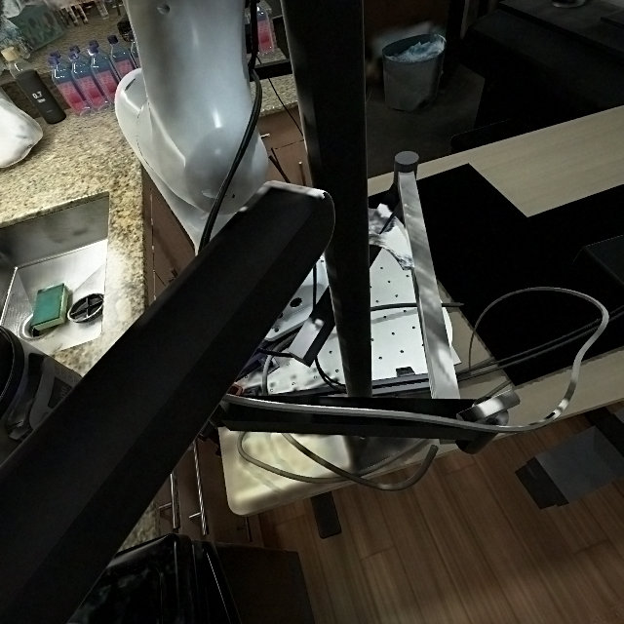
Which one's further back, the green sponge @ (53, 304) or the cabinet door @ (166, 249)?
The cabinet door
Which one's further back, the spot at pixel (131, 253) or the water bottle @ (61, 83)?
The water bottle @ (61, 83)
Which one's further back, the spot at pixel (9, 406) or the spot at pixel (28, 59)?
The spot at pixel (28, 59)
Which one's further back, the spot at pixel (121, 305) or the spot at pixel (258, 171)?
The spot at pixel (121, 305)
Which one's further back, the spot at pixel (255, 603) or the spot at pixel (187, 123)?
The spot at pixel (255, 603)
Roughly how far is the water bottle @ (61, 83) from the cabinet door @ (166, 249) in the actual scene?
Approximately 0.702 m
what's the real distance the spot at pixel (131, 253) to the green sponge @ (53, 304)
Approximately 0.314 m
